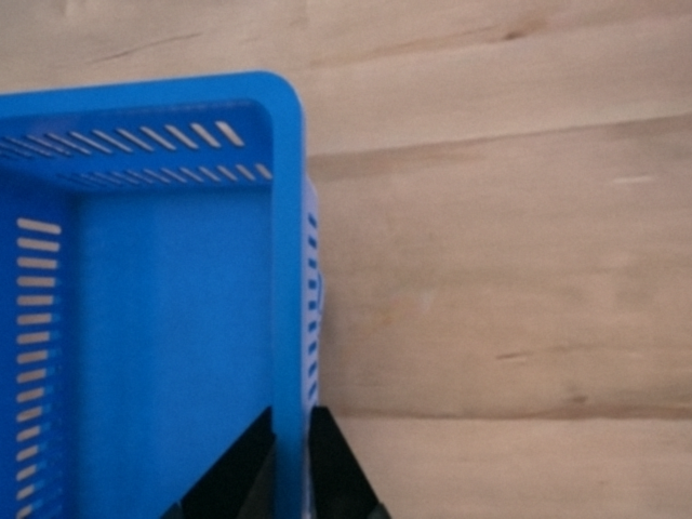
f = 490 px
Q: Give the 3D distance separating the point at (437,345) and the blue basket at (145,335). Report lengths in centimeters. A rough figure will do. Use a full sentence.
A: The Euclidean distance from the point at (437,345) to the blue basket at (145,335) measures 14 centimetres.
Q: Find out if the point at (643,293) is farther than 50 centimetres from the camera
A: No
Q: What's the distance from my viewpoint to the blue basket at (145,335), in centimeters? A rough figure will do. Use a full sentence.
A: The distance between the camera and the blue basket at (145,335) comes out to 17 centimetres.
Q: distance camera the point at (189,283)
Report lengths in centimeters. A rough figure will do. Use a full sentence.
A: The distance between the lens and the point at (189,283) is 16 centimetres.
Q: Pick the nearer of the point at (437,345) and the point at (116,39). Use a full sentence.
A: When the point at (437,345) and the point at (116,39) are compared by distance to the camera, the closer is the point at (437,345).
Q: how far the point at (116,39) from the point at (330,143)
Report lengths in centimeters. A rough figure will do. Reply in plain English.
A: Straight-line distance, the point at (116,39) to the point at (330,143): 14 centimetres.
